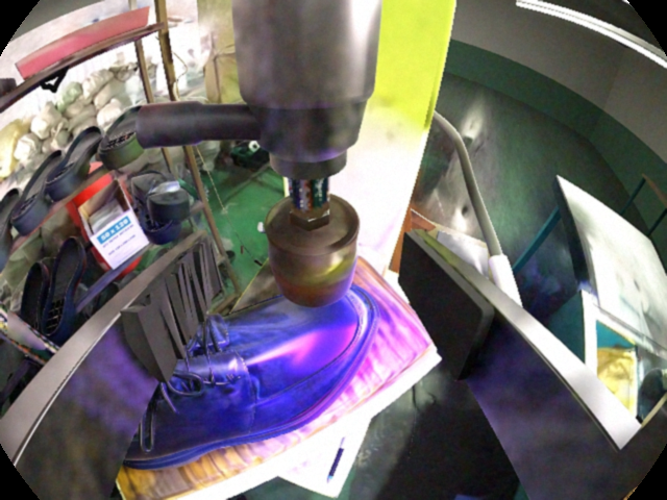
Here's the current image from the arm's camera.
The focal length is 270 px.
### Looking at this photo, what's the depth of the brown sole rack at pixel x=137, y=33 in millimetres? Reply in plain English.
Close to 242 mm.

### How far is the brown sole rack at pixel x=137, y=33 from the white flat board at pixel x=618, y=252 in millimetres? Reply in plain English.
Roughly 1495 mm in a straight line.

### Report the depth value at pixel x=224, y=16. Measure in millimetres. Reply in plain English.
The depth is 1156 mm.

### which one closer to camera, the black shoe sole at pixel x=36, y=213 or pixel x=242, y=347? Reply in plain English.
The closer one is pixel x=242, y=347.

